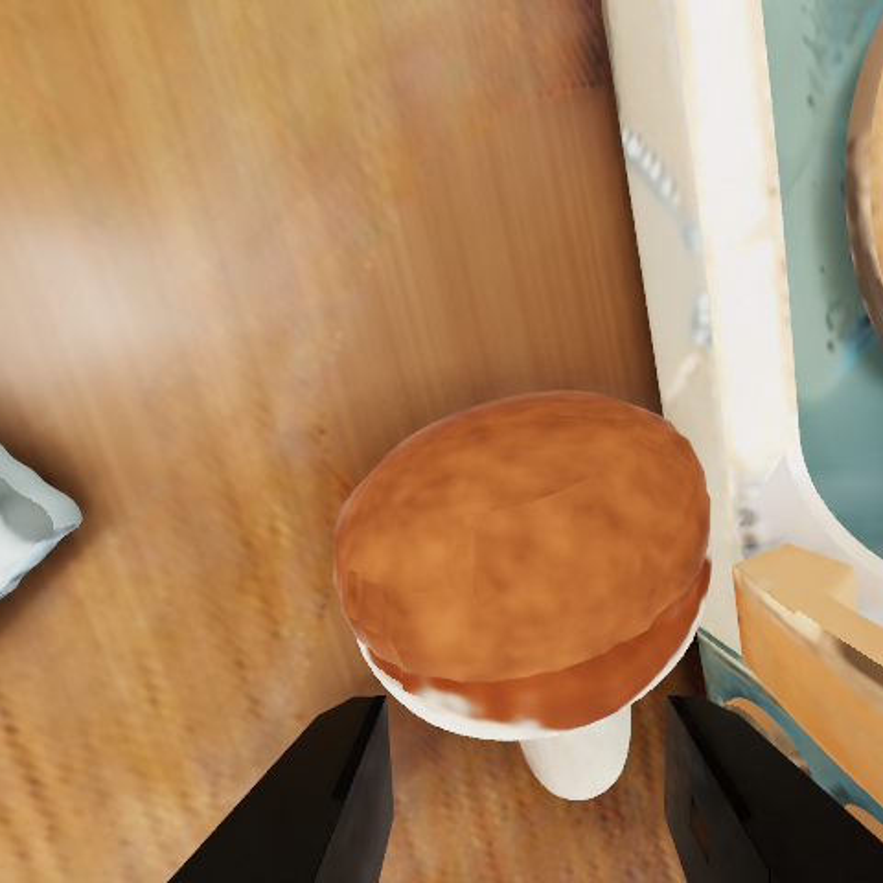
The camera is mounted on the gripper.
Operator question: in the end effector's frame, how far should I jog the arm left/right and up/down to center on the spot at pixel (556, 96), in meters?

right by 0.006 meters, then up by 0.124 meters

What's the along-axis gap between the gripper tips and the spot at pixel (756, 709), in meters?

0.008 meters

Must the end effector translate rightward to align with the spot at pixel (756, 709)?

yes

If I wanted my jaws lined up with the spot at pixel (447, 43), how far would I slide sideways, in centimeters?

left by 1.5 centimeters

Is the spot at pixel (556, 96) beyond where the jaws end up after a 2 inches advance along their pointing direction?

no

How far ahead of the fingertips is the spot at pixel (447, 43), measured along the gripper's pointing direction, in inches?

0.6 inches

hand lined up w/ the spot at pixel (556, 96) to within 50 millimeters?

no

